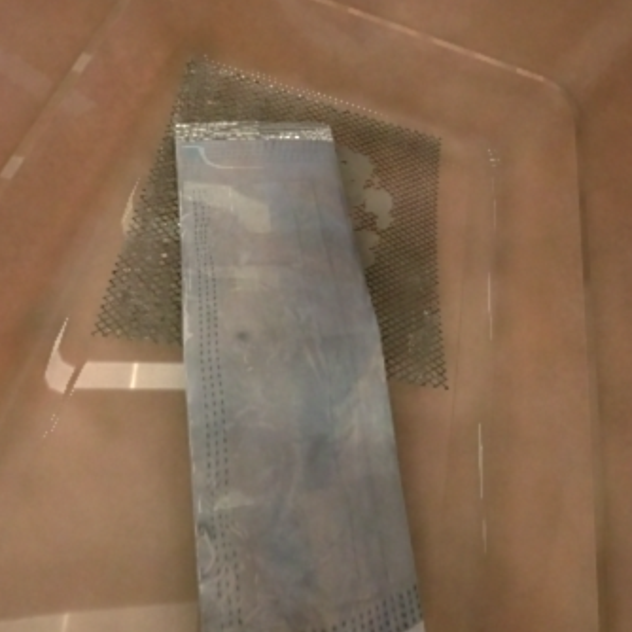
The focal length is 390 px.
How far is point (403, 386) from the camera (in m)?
0.149
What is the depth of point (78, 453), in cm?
12.2
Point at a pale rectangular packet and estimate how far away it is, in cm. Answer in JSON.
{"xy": [292, 602], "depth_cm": 10.5}
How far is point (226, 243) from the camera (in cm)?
14.1
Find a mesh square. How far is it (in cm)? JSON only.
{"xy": [364, 167], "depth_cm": 18.1}
